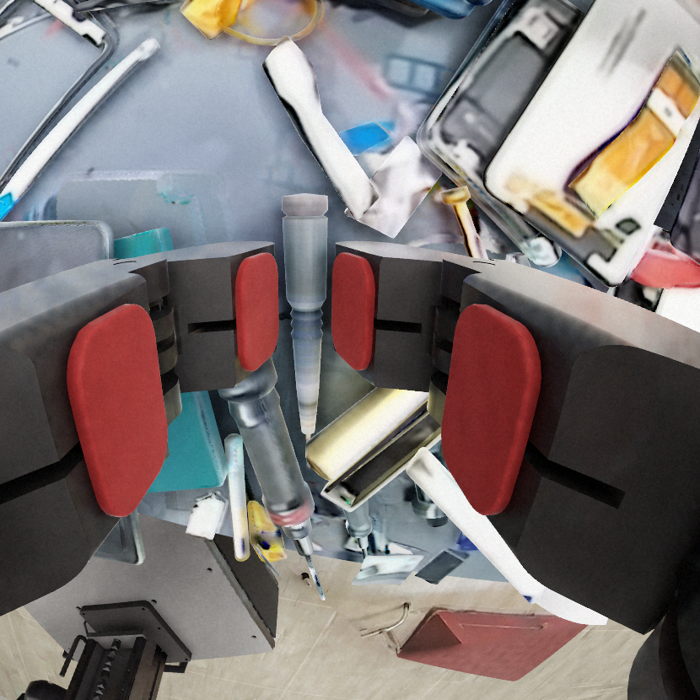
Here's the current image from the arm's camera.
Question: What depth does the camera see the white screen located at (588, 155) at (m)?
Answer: Its depth is about 0.143 metres.

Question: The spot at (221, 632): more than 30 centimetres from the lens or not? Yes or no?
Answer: yes

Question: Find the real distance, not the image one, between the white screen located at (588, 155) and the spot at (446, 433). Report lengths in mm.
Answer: I get 131 millimetres.

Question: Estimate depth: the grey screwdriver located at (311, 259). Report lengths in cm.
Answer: That's 15.1 centimetres.

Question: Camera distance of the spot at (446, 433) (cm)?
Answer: About 8.7 centimetres from the camera.

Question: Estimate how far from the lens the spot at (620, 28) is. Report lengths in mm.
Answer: Looks like 126 millimetres.

